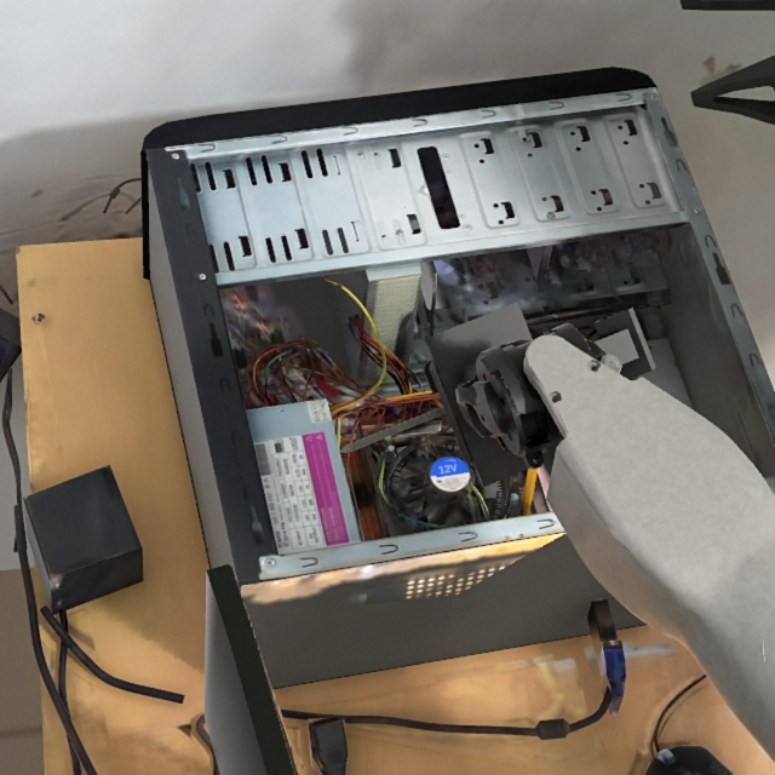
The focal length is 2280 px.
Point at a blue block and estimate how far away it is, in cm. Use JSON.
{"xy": [610, 672], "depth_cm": 163.0}
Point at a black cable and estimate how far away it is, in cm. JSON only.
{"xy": [42, 664], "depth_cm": 165.8}
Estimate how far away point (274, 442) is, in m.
1.599
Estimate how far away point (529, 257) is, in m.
1.799
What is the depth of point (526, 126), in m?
1.784
